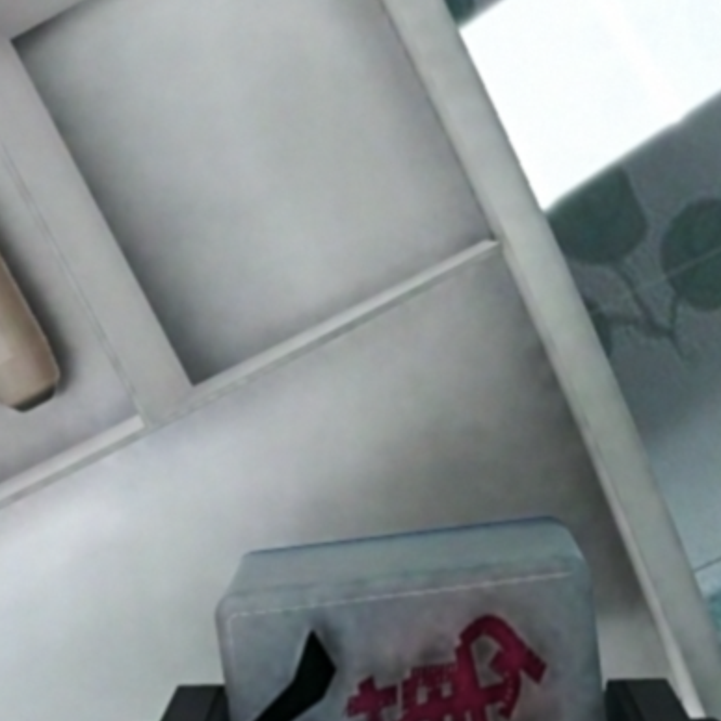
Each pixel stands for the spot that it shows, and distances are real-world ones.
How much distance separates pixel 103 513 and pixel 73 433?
13mm

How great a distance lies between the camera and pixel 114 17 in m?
0.185

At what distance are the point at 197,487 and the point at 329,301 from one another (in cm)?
3.6

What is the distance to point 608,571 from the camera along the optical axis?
194 mm

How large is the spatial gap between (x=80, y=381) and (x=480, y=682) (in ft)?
0.274

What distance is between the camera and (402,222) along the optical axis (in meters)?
0.188

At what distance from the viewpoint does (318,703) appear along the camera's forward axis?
14.2 centimetres

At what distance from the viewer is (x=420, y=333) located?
190 mm

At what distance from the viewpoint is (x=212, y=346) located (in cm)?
19.1

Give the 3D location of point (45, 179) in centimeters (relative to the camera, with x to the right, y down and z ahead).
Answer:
(-4.1, -2.4, 16.5)

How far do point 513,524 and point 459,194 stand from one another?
0.179 ft

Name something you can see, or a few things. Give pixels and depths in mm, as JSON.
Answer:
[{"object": "mahjong tile", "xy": [411, 694], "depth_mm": 141}]

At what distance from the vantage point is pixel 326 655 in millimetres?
141

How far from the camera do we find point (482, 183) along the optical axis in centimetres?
16.3

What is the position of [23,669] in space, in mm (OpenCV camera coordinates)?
(-54, 50, 199)

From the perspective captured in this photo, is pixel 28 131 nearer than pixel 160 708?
Yes
